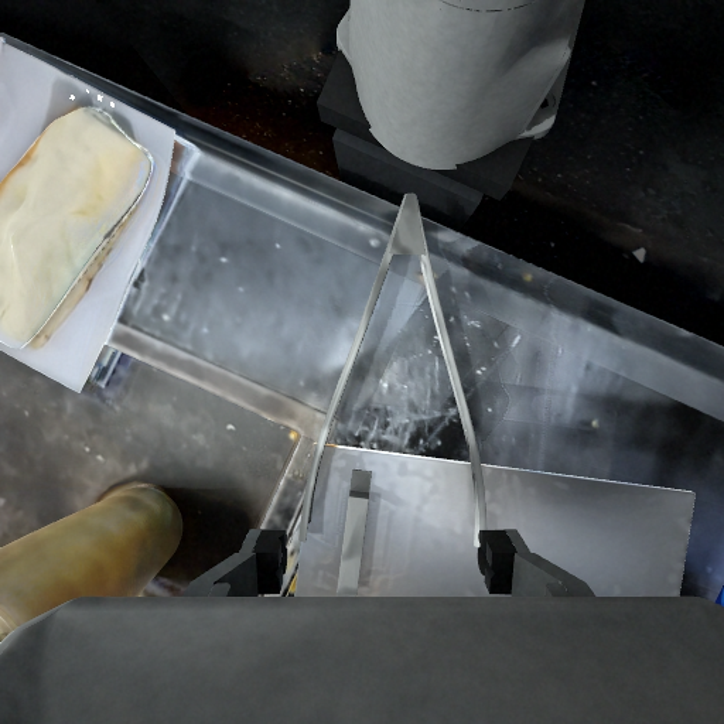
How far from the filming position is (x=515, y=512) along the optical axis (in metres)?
0.339

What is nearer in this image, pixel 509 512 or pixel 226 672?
pixel 226 672

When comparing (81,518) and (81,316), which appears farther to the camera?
(81,316)

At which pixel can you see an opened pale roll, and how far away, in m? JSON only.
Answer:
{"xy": [48, 185], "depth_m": 0.329}

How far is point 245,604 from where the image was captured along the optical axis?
0.384 ft

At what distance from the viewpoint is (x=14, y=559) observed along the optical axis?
231 mm

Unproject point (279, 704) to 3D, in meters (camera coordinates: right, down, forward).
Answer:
(-0.018, 0.074, 0.090)

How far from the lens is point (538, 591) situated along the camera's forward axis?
0.476ft

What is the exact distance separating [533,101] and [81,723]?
36.9 centimetres

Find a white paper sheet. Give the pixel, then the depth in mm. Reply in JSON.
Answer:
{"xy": [58, 349], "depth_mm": 348}

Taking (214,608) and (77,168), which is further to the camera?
(77,168)

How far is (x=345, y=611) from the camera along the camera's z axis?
0.114 m

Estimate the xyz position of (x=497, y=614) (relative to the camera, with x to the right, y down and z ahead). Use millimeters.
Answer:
(37, 68, 113)

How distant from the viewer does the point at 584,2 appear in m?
0.327

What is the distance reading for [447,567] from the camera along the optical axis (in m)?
0.342

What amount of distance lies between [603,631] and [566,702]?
0.084 ft

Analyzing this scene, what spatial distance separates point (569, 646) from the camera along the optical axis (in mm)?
104

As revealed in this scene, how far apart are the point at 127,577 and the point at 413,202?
329 millimetres

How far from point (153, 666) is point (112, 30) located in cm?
87.8
